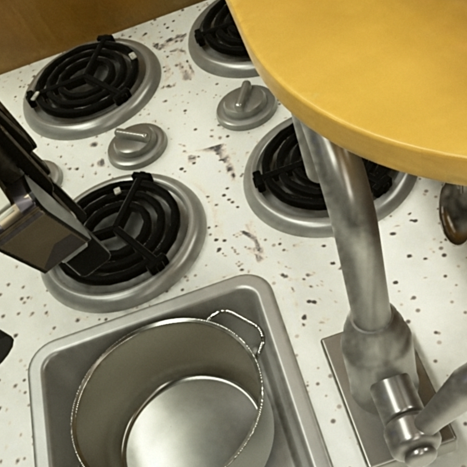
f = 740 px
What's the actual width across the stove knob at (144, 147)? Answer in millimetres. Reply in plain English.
Measured across, the stove knob at (144, 147) comes to 53 millimeters.

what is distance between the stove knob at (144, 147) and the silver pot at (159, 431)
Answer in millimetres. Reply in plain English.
Measured in 3D, the distance from the stove knob at (144, 147) to the silver pot at (159, 431) is 236 millimeters.

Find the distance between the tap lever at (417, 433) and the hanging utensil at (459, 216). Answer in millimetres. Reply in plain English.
In the real scene, the tap lever at (417, 433) and the hanging utensil at (459, 216) are separated by 134 millimeters, point to point.

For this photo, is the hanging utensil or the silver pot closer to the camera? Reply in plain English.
The nearer to the camera, of the hanging utensil and the silver pot, is the hanging utensil.

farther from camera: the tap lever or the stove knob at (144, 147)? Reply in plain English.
Out of the tap lever and the stove knob at (144, 147), the one further from the camera is the stove knob.

